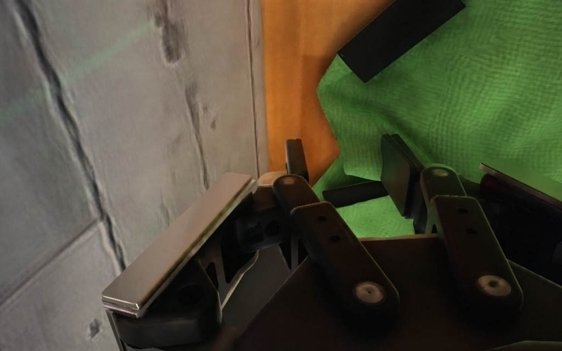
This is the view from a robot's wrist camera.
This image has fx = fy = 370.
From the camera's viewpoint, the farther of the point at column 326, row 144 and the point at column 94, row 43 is the point at column 326, row 144.
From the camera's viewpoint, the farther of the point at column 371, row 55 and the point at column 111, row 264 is the point at column 371, row 55.
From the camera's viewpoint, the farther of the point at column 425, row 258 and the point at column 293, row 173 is the point at column 293, row 173.
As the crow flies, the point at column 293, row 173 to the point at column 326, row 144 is 0.077 m.
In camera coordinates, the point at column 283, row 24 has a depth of 0.179 m.
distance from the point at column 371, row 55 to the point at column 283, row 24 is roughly 0.045 m
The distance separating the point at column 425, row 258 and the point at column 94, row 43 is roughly 0.099 m.
